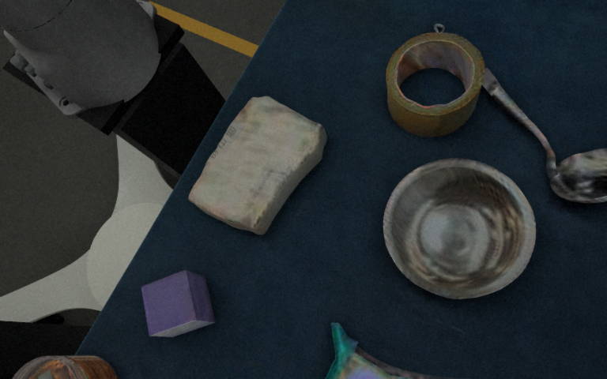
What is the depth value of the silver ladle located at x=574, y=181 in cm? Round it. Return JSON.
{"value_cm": 47}
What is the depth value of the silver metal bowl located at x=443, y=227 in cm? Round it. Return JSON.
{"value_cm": 48}
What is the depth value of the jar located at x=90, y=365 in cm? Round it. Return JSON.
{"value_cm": 47}
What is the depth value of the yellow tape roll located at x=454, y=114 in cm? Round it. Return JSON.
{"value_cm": 47}
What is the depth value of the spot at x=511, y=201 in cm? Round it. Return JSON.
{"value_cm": 44}
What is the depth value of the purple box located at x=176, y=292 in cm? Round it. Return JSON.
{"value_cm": 47}
